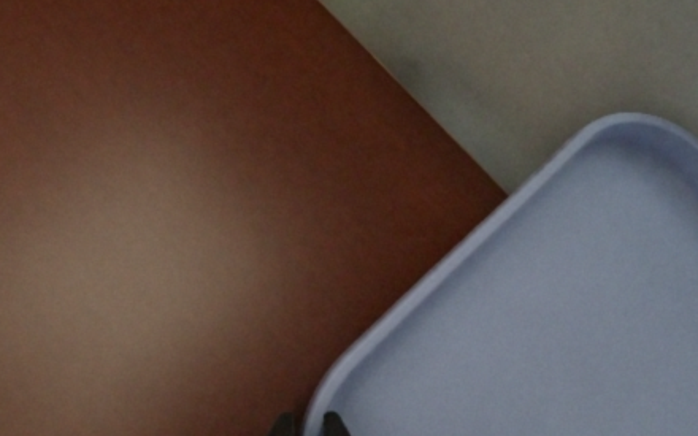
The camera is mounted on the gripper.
**Question:** What is the depth value of the surface at (156, 271)?
**Answer:** 14.7 cm.

**Question:** How far does the surface at (75, 148) lie from the point of view of this shot?
**Answer:** 15.0 cm.

**Question:** how far is it the surface at (156, 271) to the surface at (75, 148)
**Answer:** 5.4 cm.

